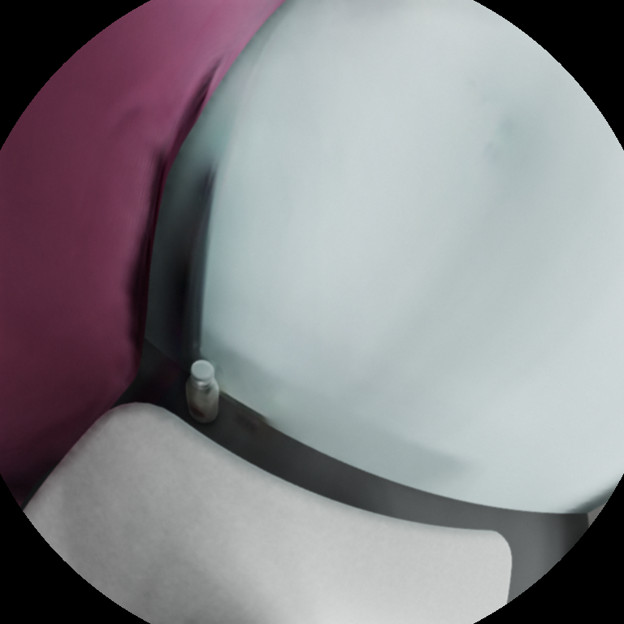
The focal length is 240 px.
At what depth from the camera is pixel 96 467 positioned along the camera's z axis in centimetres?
10.7

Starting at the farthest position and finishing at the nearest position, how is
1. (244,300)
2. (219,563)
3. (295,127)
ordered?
1. (244,300)
2. (295,127)
3. (219,563)

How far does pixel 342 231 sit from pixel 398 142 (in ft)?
0.308

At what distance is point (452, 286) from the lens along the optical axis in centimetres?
19.6

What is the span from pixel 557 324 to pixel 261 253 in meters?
0.336

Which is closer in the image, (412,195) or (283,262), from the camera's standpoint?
(412,195)

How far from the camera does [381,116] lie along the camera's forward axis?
0.139 meters

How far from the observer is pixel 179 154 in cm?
21.8

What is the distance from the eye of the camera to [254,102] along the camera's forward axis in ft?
0.528

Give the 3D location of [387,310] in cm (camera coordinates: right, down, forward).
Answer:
(7.6, -0.1, 23.7)

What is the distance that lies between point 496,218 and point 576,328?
0.166 metres

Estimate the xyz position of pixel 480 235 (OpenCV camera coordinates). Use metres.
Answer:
(0.140, -0.064, 0.160)

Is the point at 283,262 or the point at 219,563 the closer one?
the point at 219,563

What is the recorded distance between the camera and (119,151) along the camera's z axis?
0.094 meters

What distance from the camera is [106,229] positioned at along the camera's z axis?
0.406 ft

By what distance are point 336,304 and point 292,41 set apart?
10.67 inches

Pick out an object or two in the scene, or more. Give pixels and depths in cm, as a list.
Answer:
- small bottle (197, 398): 33.8 cm

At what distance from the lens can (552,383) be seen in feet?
0.627
